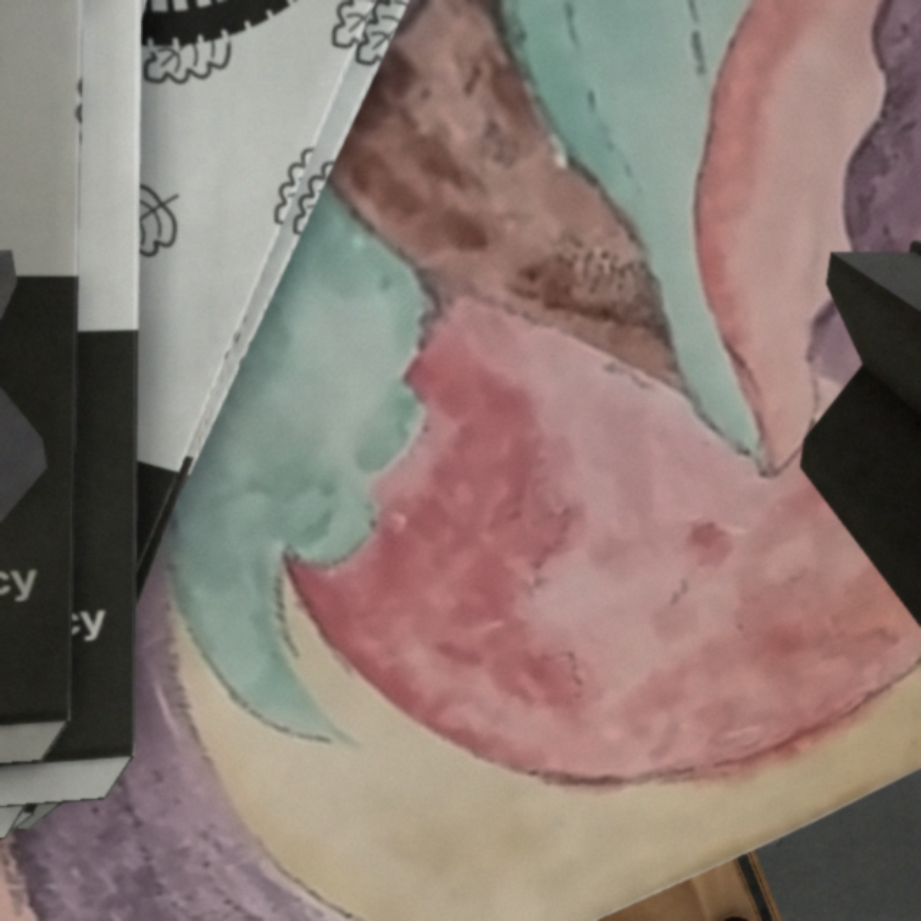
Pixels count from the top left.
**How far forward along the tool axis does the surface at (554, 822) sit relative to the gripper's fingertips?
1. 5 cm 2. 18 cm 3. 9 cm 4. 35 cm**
3. 9 cm

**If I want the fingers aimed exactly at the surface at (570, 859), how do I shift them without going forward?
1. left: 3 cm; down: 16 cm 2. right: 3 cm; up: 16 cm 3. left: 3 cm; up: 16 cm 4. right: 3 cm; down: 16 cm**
4. right: 3 cm; down: 16 cm

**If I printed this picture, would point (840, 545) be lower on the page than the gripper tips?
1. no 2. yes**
2. yes

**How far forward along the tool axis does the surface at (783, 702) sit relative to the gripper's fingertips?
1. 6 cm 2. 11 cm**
2. 11 cm

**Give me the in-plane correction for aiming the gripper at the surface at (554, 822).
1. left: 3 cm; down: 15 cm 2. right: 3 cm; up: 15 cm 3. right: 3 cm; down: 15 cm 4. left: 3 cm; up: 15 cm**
3. right: 3 cm; down: 15 cm

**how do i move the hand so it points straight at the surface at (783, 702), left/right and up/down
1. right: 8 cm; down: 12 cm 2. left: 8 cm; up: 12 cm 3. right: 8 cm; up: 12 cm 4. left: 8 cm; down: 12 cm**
1. right: 8 cm; down: 12 cm

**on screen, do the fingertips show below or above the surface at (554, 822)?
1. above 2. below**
1. above

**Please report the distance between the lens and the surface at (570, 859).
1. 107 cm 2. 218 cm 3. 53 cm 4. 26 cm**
4. 26 cm

